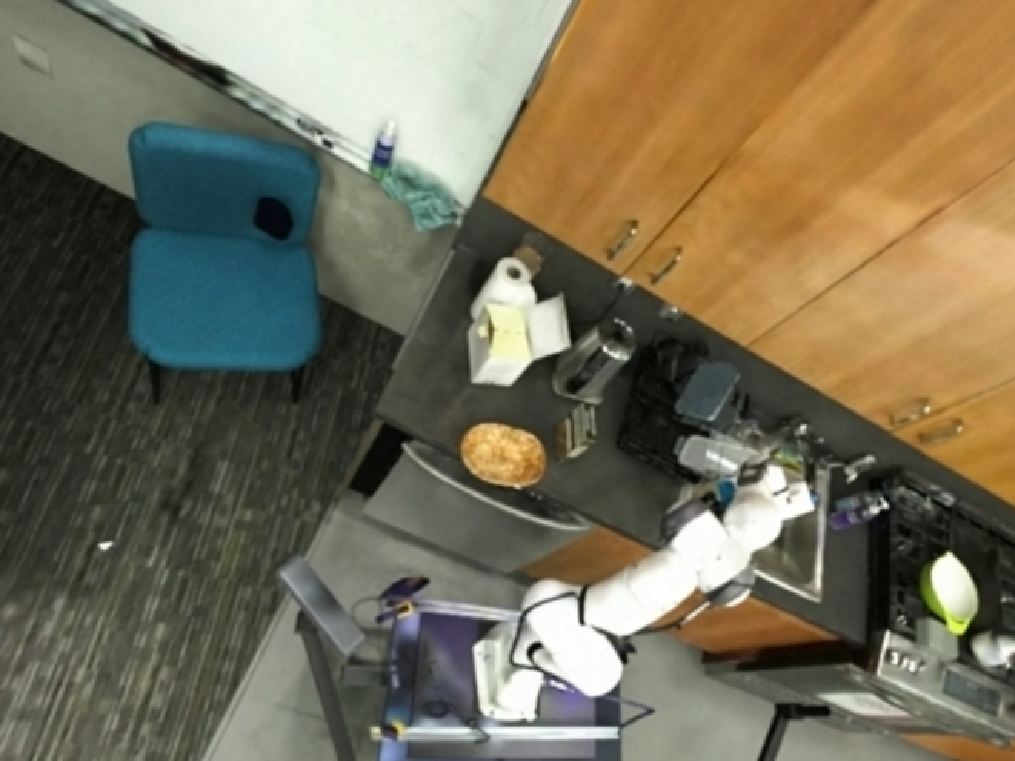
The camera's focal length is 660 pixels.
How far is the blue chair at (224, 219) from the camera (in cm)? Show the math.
Physical span ≈ 64.7 cm
Edge pixels: (224, 132), (224, 368)
Span in pixels = 368 - 132 = 236 px
Depth = focal length * physical span / span in pixels = 660 * 64.7 / 236 = 180.9 cm
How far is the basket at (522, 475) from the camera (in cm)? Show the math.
Physical span ≈ 22.4 cm
Edge pixels: (461, 447), (545, 463)
Span in pixels = sqrt((545 - 461)^2 + (463 - 447)^2) = 86 px
Depth = focal length * physical span / span in pixels = 660 * 22.4 / 86 = 171.9 cm
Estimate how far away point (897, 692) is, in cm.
215.2
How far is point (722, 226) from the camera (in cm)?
126.2
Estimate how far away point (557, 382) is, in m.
1.866
